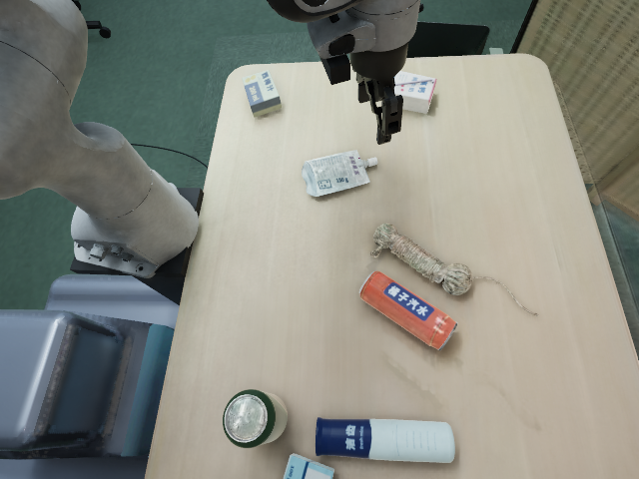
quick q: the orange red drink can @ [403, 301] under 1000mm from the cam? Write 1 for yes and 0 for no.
1
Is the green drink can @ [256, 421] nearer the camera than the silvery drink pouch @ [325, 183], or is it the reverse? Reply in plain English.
Of the green drink can @ [256, 421] and the silvery drink pouch @ [325, 183], the one in front from the camera's view is the green drink can.
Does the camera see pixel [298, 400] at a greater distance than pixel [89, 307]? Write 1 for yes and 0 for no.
0
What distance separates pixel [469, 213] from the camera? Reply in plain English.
Pixel [469, 213] lies at roughly 661mm from the camera.
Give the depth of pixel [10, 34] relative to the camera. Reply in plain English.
As far as I can tell, pixel [10, 34] is 346mm from the camera.
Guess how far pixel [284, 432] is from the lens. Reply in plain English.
Measured from the camera, pixel [284, 432] is 539mm away.
